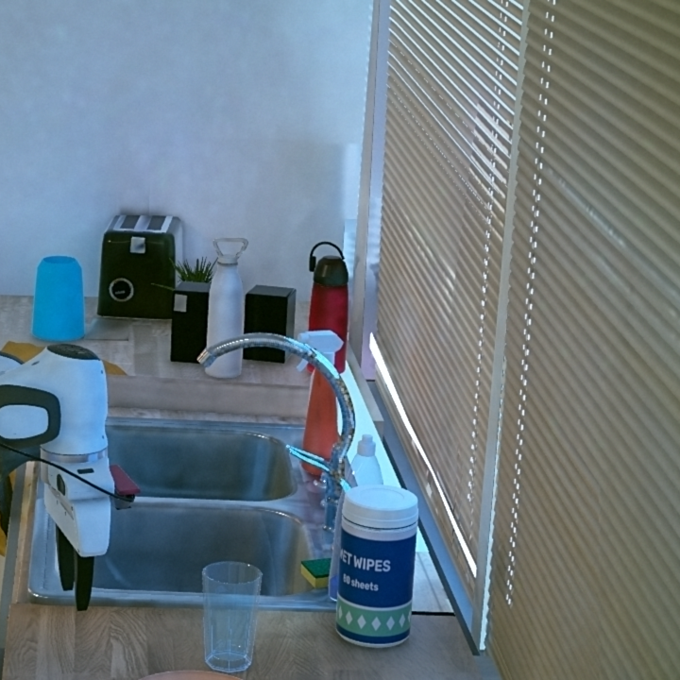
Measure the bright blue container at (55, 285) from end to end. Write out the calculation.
Physical size ≈ 18.9 cm
Opposite edges: (58, 256), (58, 340)
Apparent size = 340 - 256 = 84 px
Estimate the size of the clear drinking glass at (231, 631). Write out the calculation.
Physical size ≈ 14.9 cm
Opposite edges: (231, 561), (231, 672)
Apparent size = 672 - 561 = 111 px
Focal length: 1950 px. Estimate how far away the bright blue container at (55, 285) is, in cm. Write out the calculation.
Depth = focal length × physical size / apparent size = 1950 × 18.9 / 84 = 438.8 cm
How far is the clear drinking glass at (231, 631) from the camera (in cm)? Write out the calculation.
Depth = focal length × physical size / apparent size = 1950 × 14.9 / 111 = 261.8 cm
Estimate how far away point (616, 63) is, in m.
2.135
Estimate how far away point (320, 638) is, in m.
2.726
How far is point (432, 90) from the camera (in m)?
3.479
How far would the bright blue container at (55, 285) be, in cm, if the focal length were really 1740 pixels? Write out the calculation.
Depth = focal length × physical size / apparent size = 1740 × 18.9 / 84 = 391.5 cm
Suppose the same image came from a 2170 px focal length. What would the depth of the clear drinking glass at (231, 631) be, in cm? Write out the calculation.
Depth = focal length × physical size / apparent size = 2170 × 14.9 / 111 = 291.3 cm
